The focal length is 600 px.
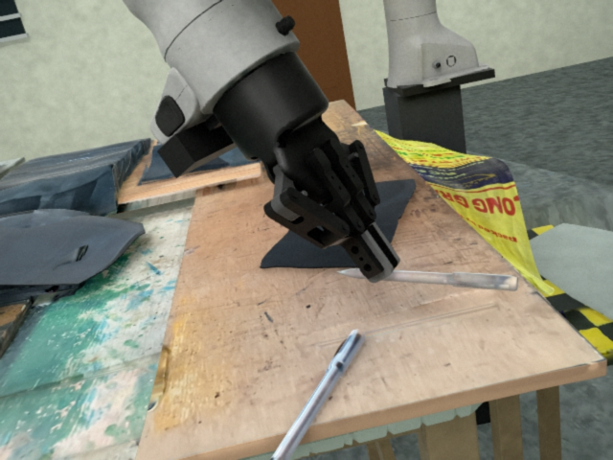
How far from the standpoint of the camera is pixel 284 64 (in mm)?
413

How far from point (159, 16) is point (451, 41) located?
3.266 ft

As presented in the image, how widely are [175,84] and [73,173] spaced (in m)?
0.570

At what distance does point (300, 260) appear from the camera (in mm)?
607

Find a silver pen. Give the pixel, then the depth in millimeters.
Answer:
(355,341), 443 millimeters

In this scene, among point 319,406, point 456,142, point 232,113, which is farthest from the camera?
point 456,142

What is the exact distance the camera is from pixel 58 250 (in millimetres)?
724

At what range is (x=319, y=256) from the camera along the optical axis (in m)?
0.606

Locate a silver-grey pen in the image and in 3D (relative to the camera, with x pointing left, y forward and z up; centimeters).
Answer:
(484, 282), at (-12.3, 41.5, -3.6)

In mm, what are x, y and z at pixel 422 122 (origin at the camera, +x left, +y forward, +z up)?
(-256, 1320, 237)

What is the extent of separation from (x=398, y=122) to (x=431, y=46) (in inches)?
6.76

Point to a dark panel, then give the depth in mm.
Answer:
[40,246], 733 mm

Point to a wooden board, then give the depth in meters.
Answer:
(134, 192), 0.924 meters

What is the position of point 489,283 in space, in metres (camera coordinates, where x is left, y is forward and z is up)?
(-0.126, 0.413, -0.037)

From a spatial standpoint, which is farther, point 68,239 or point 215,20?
point 68,239

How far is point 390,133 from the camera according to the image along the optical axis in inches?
56.97

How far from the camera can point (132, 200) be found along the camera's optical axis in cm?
88.2

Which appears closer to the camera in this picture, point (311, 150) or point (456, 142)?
point (311, 150)

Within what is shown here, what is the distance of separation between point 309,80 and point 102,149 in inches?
31.46

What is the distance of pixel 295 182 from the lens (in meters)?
0.416

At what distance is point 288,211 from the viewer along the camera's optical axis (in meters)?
0.400
